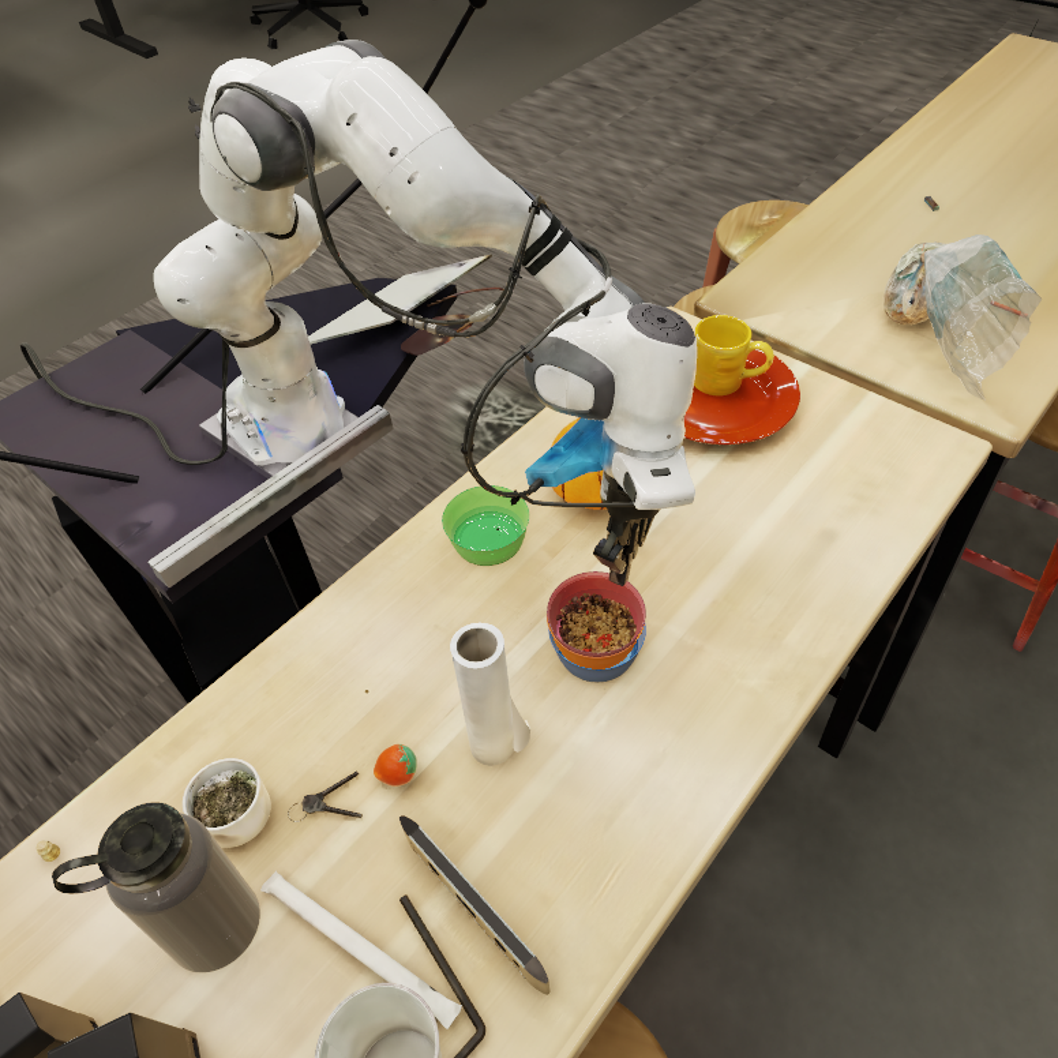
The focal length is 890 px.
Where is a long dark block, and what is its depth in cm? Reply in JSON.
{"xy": [520, 950], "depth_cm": 84.4}
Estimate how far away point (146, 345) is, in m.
1.680
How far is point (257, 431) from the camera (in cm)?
141.0
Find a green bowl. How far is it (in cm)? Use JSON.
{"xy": [477, 510], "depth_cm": 126.5}
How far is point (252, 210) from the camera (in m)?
1.075
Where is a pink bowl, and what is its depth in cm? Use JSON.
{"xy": [589, 578], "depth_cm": 110.4}
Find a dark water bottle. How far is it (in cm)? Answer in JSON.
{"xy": [224, 925], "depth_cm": 83.3}
